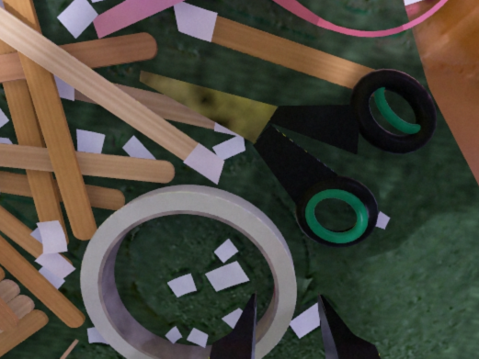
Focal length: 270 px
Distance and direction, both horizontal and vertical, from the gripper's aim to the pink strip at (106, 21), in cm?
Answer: 6.9 centimeters left, 11.3 centimeters up
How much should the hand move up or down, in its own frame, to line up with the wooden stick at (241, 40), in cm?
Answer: 10.7 centimeters up
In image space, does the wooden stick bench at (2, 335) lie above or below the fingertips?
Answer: below
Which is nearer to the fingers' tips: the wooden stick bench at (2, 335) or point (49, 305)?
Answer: point (49, 305)
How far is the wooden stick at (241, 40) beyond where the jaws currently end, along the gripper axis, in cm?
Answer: 1.1 centimeters
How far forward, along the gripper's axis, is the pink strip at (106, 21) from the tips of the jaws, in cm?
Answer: 0.9 centimeters
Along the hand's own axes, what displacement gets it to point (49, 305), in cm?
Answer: 11.4 centimeters left, 1.1 centimeters down, 0.8 centimeters forward
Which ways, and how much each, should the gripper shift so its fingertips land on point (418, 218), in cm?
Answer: 6.1 centimeters right, 3.2 centimeters up, 1.2 centimeters forward
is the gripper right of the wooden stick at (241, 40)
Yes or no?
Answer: yes
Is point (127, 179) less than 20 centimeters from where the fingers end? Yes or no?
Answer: yes
